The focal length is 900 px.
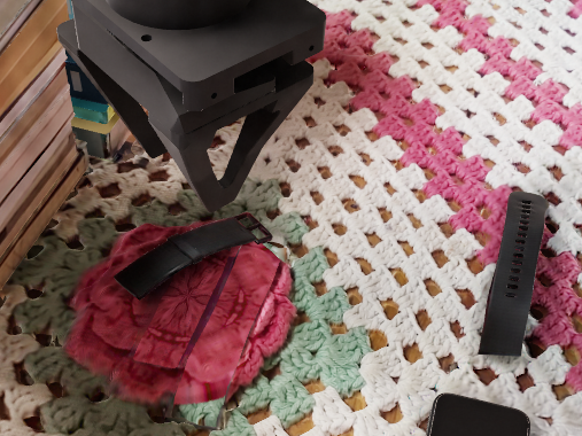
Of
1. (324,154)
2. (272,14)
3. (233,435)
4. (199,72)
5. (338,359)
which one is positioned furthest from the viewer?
(324,154)

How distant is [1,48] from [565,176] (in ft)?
1.044

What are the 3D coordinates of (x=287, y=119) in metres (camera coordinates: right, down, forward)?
(-0.002, -0.060, 0.552)

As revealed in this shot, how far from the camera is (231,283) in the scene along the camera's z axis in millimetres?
448

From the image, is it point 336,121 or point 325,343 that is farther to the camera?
point 336,121

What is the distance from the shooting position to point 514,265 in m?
0.456

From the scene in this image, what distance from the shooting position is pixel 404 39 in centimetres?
61.1

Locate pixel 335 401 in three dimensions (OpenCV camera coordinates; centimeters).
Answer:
(2.1, 8.4, 41.6)

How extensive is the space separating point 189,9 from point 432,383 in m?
0.213

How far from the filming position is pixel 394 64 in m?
0.593

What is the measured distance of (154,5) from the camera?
317 millimetres

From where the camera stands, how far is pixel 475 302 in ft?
1.523

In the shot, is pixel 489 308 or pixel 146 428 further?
pixel 489 308

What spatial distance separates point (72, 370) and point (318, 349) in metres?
0.116

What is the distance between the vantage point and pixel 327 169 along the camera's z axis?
528 mm

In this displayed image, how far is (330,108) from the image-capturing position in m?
0.560

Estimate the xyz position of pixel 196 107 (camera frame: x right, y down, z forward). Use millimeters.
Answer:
(-32, -38, 312)

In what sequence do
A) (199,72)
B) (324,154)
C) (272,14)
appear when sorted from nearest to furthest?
(199,72) → (272,14) → (324,154)

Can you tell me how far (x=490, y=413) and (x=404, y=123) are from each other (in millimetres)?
211

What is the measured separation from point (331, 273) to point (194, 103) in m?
0.181

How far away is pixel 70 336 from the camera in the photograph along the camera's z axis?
0.434m

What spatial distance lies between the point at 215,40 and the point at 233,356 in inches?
6.36

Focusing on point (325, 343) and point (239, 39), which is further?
point (325, 343)
